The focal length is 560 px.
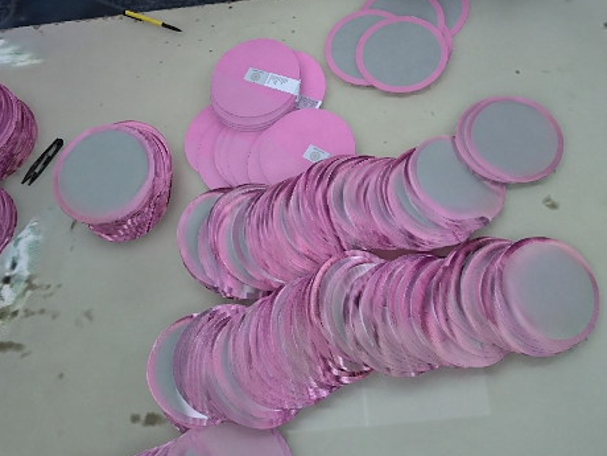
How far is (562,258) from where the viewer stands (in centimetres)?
81.5

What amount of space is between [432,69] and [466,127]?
138mm

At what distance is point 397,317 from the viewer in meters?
0.76

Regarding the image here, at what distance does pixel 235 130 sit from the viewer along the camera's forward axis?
3.279ft

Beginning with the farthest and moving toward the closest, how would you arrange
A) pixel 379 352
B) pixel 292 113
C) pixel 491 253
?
pixel 292 113 → pixel 491 253 → pixel 379 352

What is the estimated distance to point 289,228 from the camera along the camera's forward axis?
82.7cm

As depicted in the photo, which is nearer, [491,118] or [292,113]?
[491,118]

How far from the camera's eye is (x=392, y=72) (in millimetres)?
985

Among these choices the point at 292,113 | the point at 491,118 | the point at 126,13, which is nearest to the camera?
the point at 491,118

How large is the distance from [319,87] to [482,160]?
0.32 meters

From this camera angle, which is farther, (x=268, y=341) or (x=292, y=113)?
(x=292, y=113)

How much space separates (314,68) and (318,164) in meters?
0.24

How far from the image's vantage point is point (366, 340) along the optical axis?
0.75 metres

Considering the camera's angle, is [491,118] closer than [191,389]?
No

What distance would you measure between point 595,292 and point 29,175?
98.6cm

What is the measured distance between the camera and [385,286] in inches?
30.91

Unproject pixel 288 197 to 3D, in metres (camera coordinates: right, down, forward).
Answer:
(-0.022, -0.046, 0.851)

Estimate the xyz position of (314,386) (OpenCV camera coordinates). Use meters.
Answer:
(0.016, 0.220, 0.777)

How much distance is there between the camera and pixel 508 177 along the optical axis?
866 millimetres

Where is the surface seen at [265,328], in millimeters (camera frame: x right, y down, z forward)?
(-52, 140, 789)

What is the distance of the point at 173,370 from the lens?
803 millimetres

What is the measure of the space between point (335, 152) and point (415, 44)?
260 millimetres

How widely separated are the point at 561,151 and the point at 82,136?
2.543 ft
